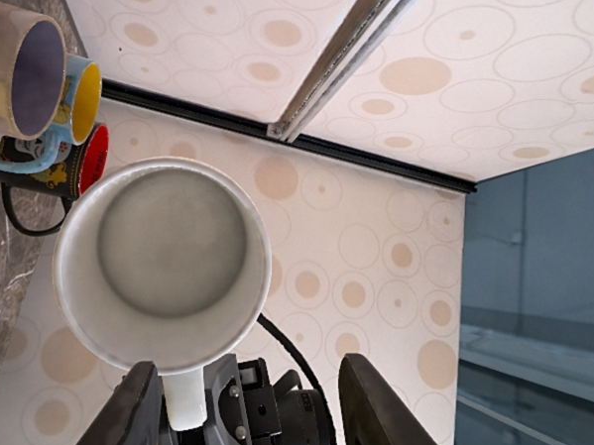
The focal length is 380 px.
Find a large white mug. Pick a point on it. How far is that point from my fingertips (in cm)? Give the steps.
Where the fingertips would meet: pixel (249, 376), depth ~ 9.8 cm
Large white mug: pixel (156, 242), depth ~ 21.8 cm
Ahead = object depth - fingertip depth = 21.8 - 9.8 = 12.0 cm
Right of the fingertips ~ -5.2 cm
Down from the fingertips ~ -1.8 cm
Straight-line distance = sqrt(ahead**2 + right**2 + down**2) = sqrt(12.0**2 + (-5.2)**2 + (-1.8)**2) = 13.2 cm
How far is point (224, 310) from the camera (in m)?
0.197
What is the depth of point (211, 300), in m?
0.222
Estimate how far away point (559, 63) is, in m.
0.513
